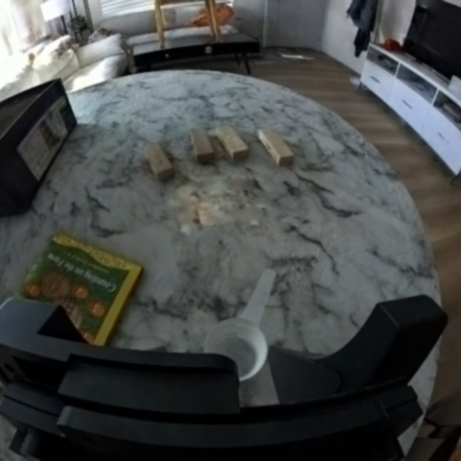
Would the hand remain short of the wooden block at (152, 157) following a 54 cm forward move along its axis?
no
Is the target, the wooden block at (152, 157), left or right of where the fingers are?
left
Tell the distance of the fingers tips to the point at (389, 178).
36.7 cm
in gripper frame, up/down to the measuring spoon at (251, 356)?
5.2 cm down
Under 12 cm from my fingertips to the point at (353, 215)?
no
How much reach is still needed along the approach axis to get level with the measuring spoon at (251, 356)?
3.7 cm
What lateral correction lines the TCP up with the measuring spoon at (251, 356)?
3.0 cm to the right
